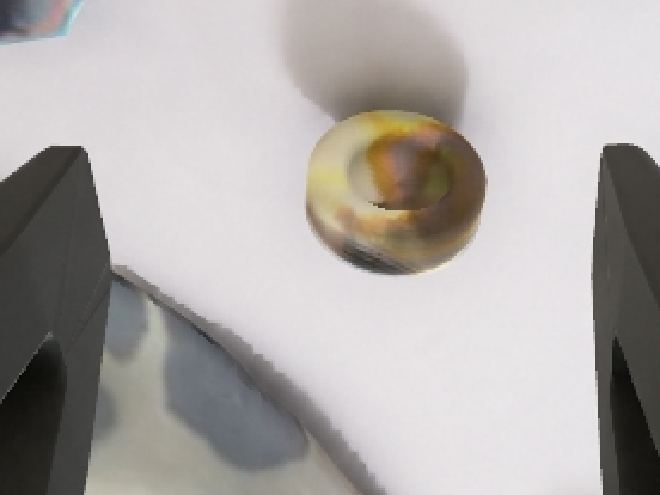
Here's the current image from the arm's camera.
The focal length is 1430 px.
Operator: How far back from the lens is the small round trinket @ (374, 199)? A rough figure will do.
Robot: 0.14 metres
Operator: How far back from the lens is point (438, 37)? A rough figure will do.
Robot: 0.14 metres
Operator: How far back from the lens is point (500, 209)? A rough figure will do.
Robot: 0.16 metres
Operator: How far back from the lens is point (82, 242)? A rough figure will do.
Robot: 0.11 metres
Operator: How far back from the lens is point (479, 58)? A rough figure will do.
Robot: 0.14 metres
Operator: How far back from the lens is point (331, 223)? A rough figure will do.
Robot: 0.14 metres
